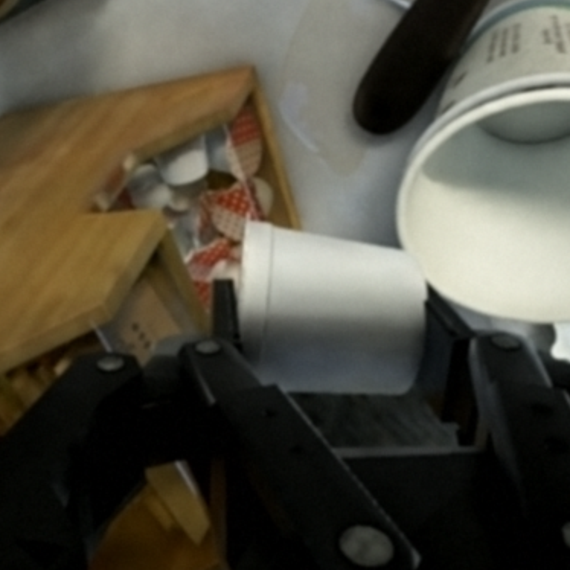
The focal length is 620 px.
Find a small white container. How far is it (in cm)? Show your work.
Pixel: (302, 281)
Edges: (237, 298), (425, 317)
Span in the image = √((425 - 237)² + (317 - 298)²) = 189 px
True span ≈ 4.5 cm
Distance = focal length × true span / span in the image = 620 × 4.5 / 189 = 14.8 cm
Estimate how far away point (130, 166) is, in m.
0.286
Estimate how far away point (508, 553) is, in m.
0.077
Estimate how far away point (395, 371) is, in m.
0.150
